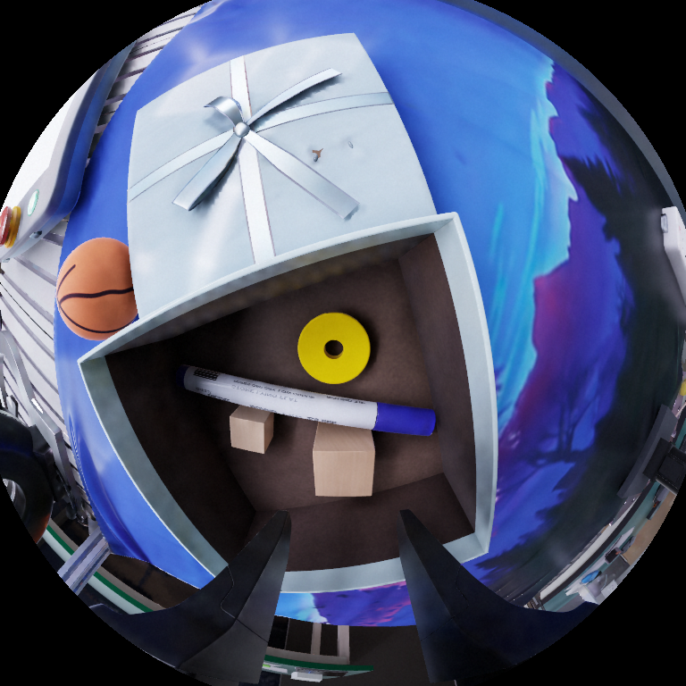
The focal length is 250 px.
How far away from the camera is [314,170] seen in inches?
3.48

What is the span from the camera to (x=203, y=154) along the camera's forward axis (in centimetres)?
8.5

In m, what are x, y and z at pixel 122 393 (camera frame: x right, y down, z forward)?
(-0.101, 0.023, 0.083)

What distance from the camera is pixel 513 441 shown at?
0.145 metres

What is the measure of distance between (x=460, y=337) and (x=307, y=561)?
141 millimetres

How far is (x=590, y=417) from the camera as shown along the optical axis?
145 millimetres

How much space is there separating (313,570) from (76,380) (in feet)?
0.834

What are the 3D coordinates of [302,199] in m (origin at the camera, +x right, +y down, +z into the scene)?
(-0.017, -0.058, 0.091)

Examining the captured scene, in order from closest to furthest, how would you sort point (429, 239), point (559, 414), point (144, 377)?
point (429, 239) → point (144, 377) → point (559, 414)

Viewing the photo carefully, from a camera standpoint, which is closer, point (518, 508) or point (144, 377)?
point (144, 377)

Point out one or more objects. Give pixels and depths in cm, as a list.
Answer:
- yellow disc [335, 322]: 12.2 cm
- wooden block [351, 475]: 11.2 cm

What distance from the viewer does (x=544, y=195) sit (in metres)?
0.114

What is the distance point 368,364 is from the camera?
134 millimetres

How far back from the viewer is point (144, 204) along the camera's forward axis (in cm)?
8.9

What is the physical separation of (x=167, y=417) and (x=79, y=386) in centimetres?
15.7

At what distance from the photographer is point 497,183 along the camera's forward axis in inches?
4.53

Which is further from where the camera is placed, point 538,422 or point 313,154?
point 538,422

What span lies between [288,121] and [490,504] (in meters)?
0.184
